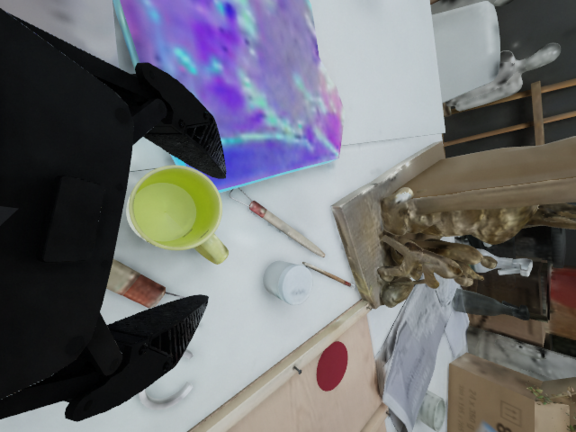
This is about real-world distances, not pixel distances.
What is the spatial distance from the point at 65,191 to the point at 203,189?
0.199 meters

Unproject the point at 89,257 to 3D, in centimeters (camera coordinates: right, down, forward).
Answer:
(-5.4, 1.1, 6.1)

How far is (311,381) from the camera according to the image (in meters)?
0.418

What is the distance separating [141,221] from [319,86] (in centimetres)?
36.5

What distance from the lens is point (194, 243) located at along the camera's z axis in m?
0.216

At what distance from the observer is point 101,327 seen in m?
0.083

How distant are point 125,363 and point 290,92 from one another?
15.27 inches

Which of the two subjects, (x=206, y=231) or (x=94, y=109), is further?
(x=206, y=231)

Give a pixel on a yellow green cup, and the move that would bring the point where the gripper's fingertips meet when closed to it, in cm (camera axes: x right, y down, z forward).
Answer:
(178,222), offset (-8.3, -0.9, 8.9)

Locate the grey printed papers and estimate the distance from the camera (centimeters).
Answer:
(412,344), 64.3 centimeters

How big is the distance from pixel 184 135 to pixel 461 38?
5.283ft

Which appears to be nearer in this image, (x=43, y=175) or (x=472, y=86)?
(x=43, y=175)

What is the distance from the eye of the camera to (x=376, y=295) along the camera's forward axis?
0.504 meters

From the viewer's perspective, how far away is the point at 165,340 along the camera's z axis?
12.1cm

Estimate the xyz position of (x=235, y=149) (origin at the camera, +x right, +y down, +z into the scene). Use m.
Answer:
(-0.072, -0.091, 0.309)

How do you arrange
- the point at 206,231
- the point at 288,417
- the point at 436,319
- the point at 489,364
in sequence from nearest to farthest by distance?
the point at 206,231, the point at 288,417, the point at 436,319, the point at 489,364

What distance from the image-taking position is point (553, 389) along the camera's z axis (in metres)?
0.676

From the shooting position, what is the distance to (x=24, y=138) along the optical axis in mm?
48

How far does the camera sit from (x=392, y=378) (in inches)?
22.70

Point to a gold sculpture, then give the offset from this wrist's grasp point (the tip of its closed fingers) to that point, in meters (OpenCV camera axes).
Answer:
(516, 193), offset (0.420, -0.054, 0.157)
